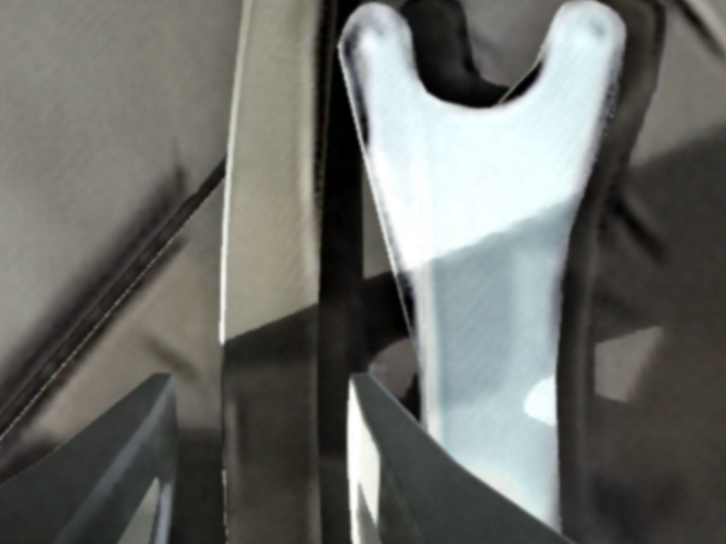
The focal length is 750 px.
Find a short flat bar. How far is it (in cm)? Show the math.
Position in the image: (303, 19)
Edge pixels: (222, 240), (320, 244)
Size in the image = √((320 - 222)² + (244 - 240)²) = 98 px
Physical size ≈ 1.5 cm
Depth = focal length × physical size / size in the image = 750 × 1.5 / 98 = 11.5 cm
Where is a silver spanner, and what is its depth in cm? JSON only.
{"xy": [487, 356], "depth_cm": 11.1}
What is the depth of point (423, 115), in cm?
11.2
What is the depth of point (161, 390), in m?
0.096
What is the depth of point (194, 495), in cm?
11.6
